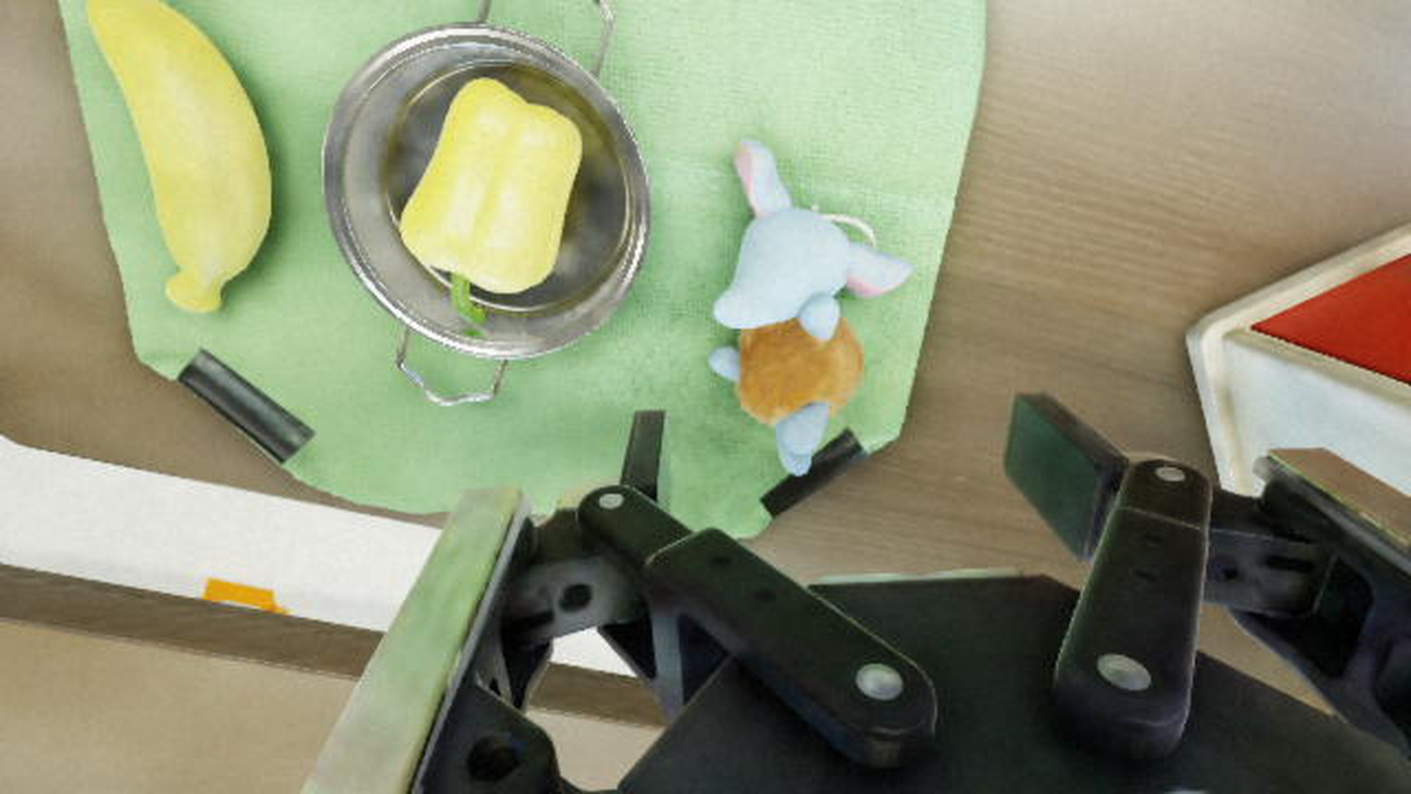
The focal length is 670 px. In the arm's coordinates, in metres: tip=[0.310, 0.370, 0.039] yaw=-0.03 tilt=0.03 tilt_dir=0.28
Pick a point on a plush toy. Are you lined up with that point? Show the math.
Plush toy: at (814, 353)
Where the gripper would land: (792, 342)
Error right in the picture ≈ 0.007 m
Error up in the picture ≈ -0.003 m
Picture right, in the arm's axes = (cos(yaw), sin(yaw)) = (cos(-0.03), sin(-0.03)) = (1.000, -0.030)
Picture up, in the arm's axes = (-sin(yaw), cos(yaw)) = (0.030, 1.000)
Move = error right × picture right + error up × picture up = 0.007 × (1.000, -0.030) + (-0.003) × (0.030, 1.000) = (0.007, -0.003) m
Goal = tip + move = (0.310, 0.370) + (0.007, -0.003) = (0.317, 0.367) m
Distance to move = √(0.007² + (-0.003)²) = 0.008 m
Lined up (within 0.02 m)? 0.008 < 0.02, so yes
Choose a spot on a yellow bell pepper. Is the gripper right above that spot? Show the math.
Yellow bell pepper: at (477, 188)
Where the gripper would land: (792, 342)
Error right in the picture ≈ -0.093 m
Error up in the picture ≈ 0.055 m
Picture right, in the arm's axes = (cos(yaw), sin(yaw)) = (cos(-0.03), sin(-0.03)) = (1.000, -0.030)
Picture up, in the arm's axes = (-sin(yaw), cos(yaw)) = (0.030, 1.000)
Move = error right × picture right + error up × picture up = -0.093 × (1.000, -0.030) + 0.055 × (0.030, 1.000) = (-0.091, 0.058) m
Goal = tip + move = (0.310, 0.370) + (-0.091, 0.058) = (0.219, 0.428) m
Distance to move = √((-0.091)² + 0.058²) = 0.108 m
Lined up (within 0.02 m)? 0.108 ≥ 0.02, so no
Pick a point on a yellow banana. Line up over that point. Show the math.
Yellow banana: at (192, 122)
Where the gripper would land: (792, 342)
Error right in the picture ≈ -0.175 m
Error up in the picture ≈ 0.077 m
Picture right, in the arm's axes = (cos(yaw), sin(yaw)) = (cos(-0.03), sin(-0.03)) = (1.000, -0.030)
Picture up, in the arm's axes = (-sin(yaw), cos(yaw)) = (0.030, 1.000)
Move = error right × picture right + error up × picture up = -0.175 × (1.000, -0.030) + 0.077 × (0.030, 1.000) = (-0.173, 0.082) m
Goal = tip + move = (0.310, 0.370) + (-0.173, 0.082) = (0.137, 0.452) m
Distance to move = √((-0.173)² + 0.082²) = 0.191 m
Lined up already (within 0.02 m)? 0.191 ≥ 0.02, so no
